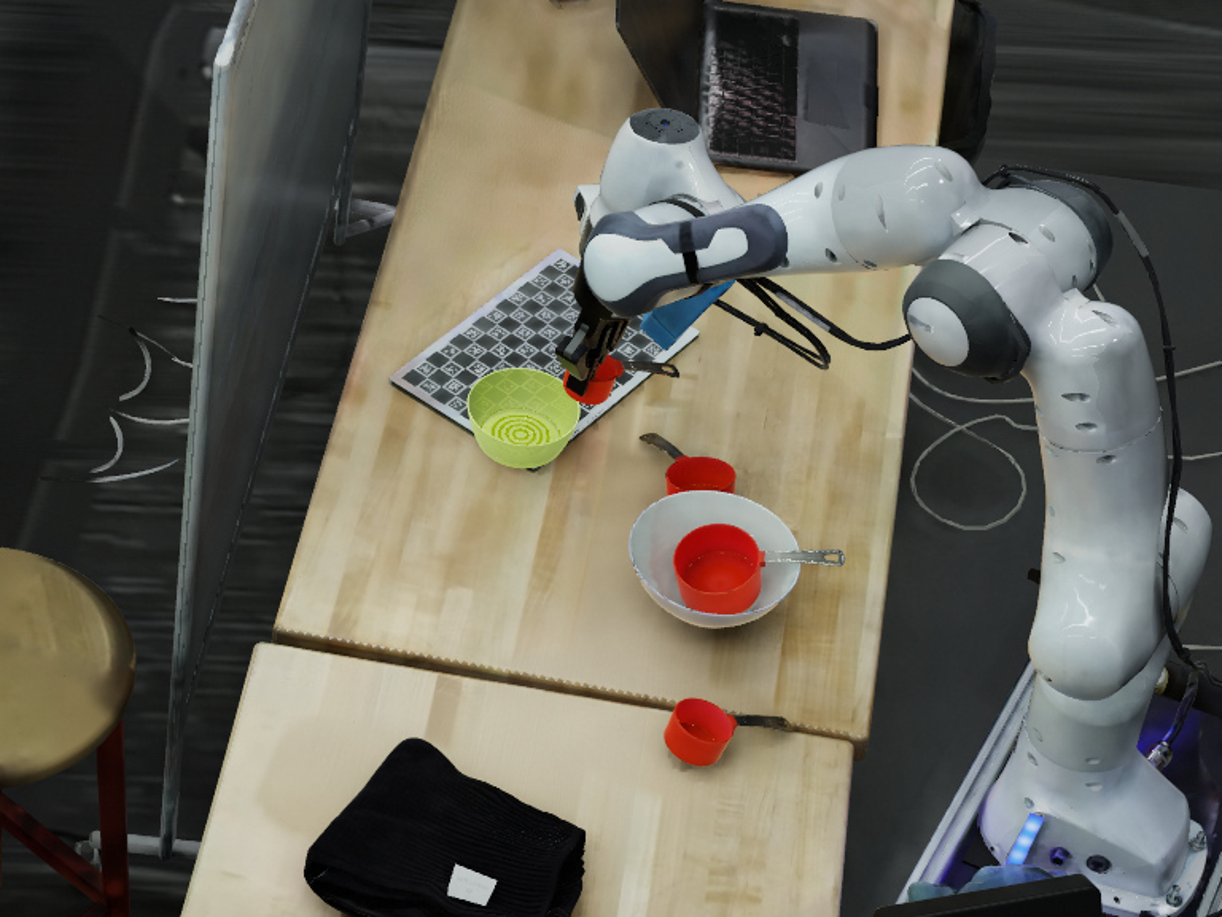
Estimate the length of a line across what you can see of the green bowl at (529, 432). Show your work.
Actual span ≈ 11.5 cm
Opposite edges: (469, 417), (578, 417)
Span in the image = 578 − 469 = 109 px
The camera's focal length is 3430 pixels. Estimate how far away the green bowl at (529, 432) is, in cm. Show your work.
Depth = focal length × actual span ÷ span in the image = 3430 × 11.5 ÷ 109 = 361.9 cm
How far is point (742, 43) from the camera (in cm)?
415.2
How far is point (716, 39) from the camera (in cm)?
415.3
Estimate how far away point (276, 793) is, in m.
3.24
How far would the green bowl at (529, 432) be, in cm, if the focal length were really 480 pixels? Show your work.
Depth = focal length × actual span ÷ span in the image = 480 × 11.5 ÷ 109 = 50.6 cm
